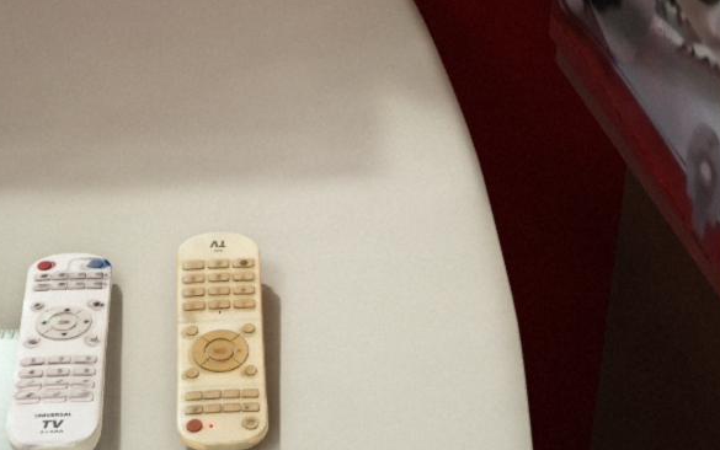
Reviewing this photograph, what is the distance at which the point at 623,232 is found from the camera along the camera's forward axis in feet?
4.982

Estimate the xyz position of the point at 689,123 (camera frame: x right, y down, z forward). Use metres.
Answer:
(0.210, -0.065, 1.148)

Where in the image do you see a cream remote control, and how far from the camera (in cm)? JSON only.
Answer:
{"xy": [225, 359], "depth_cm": 90.2}

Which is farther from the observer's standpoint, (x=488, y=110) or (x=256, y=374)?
(x=488, y=110)

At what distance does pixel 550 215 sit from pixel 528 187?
0.133ft

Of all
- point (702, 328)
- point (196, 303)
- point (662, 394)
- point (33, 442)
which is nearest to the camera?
point (33, 442)

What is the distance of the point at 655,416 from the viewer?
1523 millimetres

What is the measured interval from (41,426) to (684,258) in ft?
2.246

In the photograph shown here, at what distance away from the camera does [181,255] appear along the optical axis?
37.62 inches

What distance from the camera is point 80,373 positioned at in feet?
2.915

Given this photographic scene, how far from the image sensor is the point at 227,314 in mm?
925

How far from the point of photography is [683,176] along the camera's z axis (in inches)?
46.13

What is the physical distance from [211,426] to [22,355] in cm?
10.6

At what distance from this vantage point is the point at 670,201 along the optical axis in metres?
1.200

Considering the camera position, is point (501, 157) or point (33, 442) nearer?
point (33, 442)

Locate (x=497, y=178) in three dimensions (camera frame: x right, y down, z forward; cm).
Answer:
(12.5, -4.2, 162.9)

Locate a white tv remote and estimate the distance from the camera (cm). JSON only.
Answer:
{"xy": [79, 299], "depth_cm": 93.9}

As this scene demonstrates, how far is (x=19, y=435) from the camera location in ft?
2.797

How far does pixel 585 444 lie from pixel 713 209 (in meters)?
0.753
